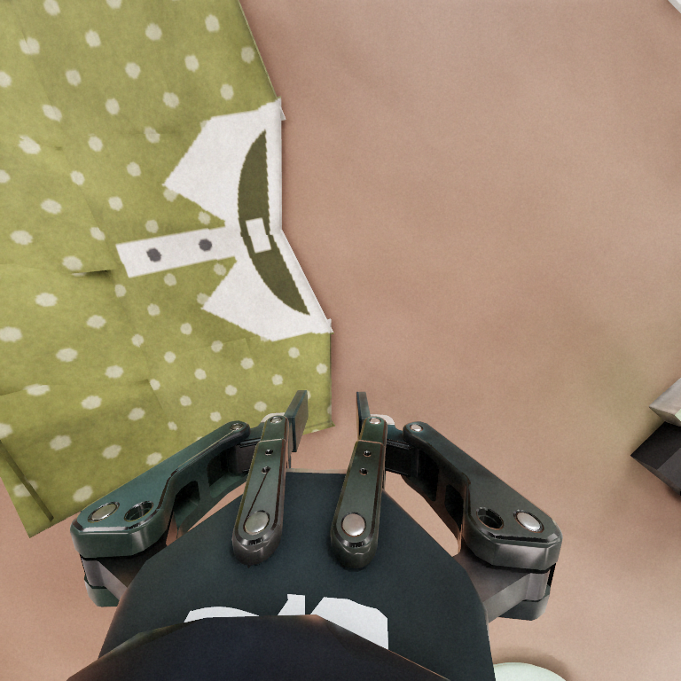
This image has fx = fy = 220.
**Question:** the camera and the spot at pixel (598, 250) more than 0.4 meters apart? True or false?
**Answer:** False

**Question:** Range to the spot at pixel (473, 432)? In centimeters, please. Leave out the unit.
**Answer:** 20.2

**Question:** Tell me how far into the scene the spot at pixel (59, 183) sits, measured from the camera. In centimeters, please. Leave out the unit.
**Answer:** 14.4

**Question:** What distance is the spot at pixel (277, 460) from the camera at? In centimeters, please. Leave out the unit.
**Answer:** 8.0

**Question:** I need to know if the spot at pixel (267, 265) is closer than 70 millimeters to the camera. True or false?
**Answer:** False

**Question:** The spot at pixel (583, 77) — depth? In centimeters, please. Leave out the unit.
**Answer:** 15.5

